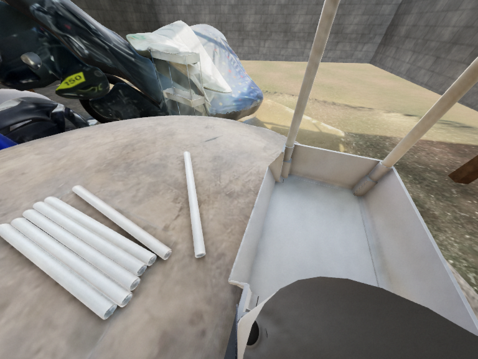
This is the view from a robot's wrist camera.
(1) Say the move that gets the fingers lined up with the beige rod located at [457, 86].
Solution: Right: 22.4 centimetres, up: 15.0 centimetres.
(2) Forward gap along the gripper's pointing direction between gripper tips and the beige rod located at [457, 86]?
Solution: 10.9 centimetres.
